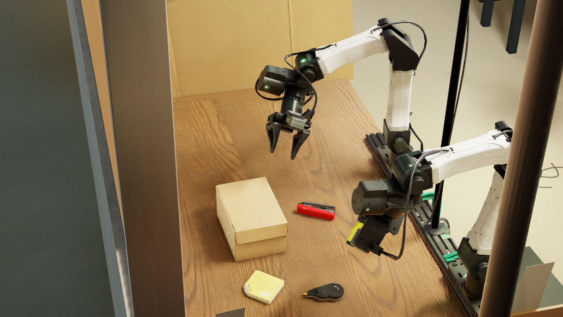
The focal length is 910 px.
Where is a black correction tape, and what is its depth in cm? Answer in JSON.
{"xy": [336, 292], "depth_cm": 218.1}
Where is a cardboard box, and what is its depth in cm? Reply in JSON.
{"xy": [239, 199], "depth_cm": 234.4}
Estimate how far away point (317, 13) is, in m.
2.889
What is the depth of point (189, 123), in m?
2.820
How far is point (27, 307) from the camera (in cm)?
319.0
